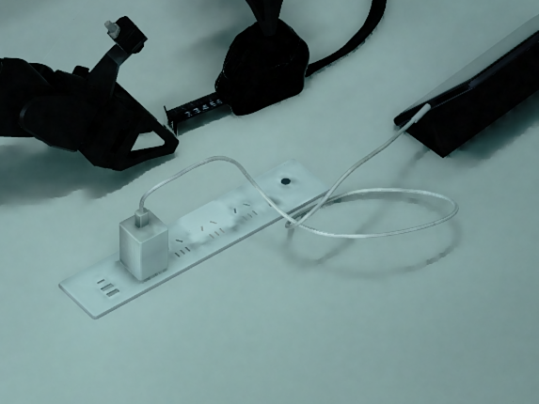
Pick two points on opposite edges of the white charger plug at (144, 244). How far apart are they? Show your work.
Real span ~ 4.7 cm
Edge pixels: (119, 244), (168, 244)
Span in the image = 168 - 119 = 49 px
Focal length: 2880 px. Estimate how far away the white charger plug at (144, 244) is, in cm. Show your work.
Depth = focal length * real span / span in the image = 2880 * 4.7 / 49 = 276.2 cm
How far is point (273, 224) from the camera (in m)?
2.80
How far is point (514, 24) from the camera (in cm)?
303.2
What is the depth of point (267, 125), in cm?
291.2
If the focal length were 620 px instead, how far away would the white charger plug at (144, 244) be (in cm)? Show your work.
Depth = focal length * real span / span in the image = 620 * 4.7 / 49 = 59.5 cm
